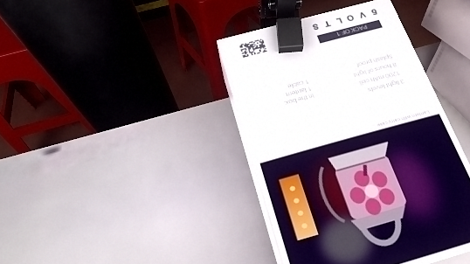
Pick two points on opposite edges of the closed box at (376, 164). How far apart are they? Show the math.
Actual size ≈ 11.9 cm
Endpoints: (258, 199), (458, 141)
Size in pixels = √((458 - 258)² + (199 - 141)²) = 208 px
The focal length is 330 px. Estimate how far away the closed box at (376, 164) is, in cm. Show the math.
Depth = focal length · actual size / size in pixels = 330 · 11.9 / 208 = 18.9 cm
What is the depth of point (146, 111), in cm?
44.9
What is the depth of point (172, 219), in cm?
26.2
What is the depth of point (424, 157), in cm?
18.5
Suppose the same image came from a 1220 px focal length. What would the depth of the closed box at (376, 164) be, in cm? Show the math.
Depth = focal length · actual size / size in pixels = 1220 · 11.9 / 208 = 69.8 cm
